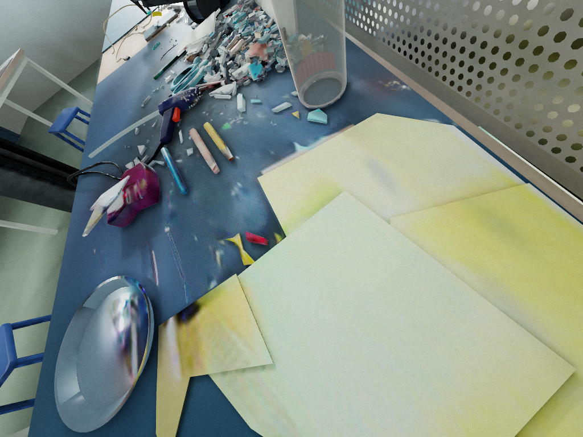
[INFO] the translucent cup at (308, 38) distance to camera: 18 cm.
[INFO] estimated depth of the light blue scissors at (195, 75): 40 cm.
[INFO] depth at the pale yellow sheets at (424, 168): 19 cm.
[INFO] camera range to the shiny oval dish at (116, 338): 24 cm.
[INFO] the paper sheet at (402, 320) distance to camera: 15 cm.
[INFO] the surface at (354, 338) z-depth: 16 cm.
